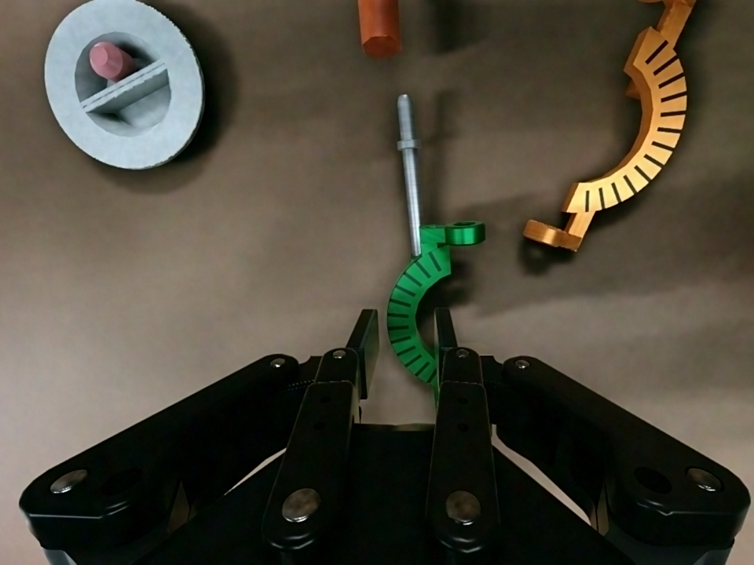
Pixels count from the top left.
> How far forward is the light grey round disc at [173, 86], measured from the fingertips along where the gripper points? (in cm) Round it. Just the number.
3
> How far forward is the pink short cylinder, measured from the fingertips along where the gripper points? (in cm) Round it. Just the number.
3
> How far forward is the point at [155, 18], measured from the fingertips along where the gripper points? (in cm) Round it. Just the number.
4
